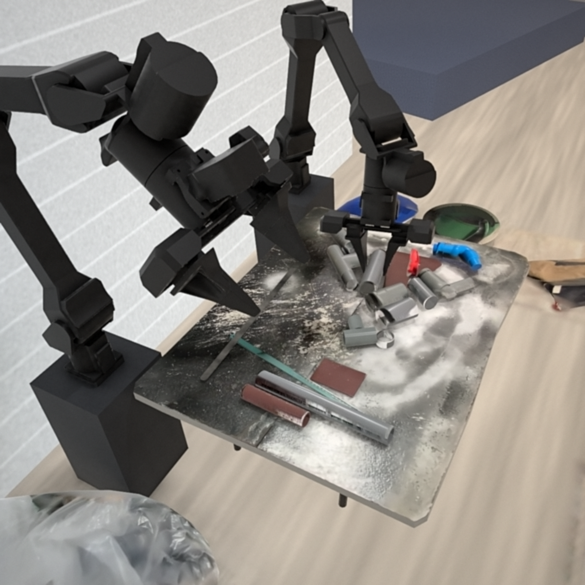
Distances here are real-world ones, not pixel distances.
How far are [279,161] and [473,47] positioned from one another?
1994 millimetres

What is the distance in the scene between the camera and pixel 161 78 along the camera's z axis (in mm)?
444

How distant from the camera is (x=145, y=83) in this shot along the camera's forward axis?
0.458m

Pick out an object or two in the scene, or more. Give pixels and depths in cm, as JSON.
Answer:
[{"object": "reddish-brown hollow cylinder", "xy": [252, 394], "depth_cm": 79.1}, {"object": "reddish-brown rectangular sheet", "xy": [350, 379], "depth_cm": 82.4}, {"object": "blue pipe elbow", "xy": [466, 256], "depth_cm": 99.6}, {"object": "long grey pipe", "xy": [376, 430], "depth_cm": 72.8}]

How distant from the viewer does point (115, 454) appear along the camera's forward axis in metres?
0.866

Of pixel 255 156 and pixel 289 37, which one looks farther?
pixel 289 37

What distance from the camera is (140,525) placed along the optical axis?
32.86 inches

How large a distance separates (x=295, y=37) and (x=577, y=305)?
2.745 feet

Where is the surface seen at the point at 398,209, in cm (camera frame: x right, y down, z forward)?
(17.9, -14.1, 97.6)

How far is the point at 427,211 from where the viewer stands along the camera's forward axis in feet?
5.076

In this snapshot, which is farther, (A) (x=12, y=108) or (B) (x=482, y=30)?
(B) (x=482, y=30)

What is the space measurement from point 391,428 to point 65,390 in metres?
0.477

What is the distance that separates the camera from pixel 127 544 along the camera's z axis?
2.652ft

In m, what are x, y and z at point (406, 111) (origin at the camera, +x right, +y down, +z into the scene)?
(0.436, -0.690, 2.200)

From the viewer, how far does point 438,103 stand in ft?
6.925

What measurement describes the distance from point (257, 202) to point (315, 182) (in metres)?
0.746

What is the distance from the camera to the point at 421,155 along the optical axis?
83.7 cm

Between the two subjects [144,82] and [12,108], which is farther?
[12,108]
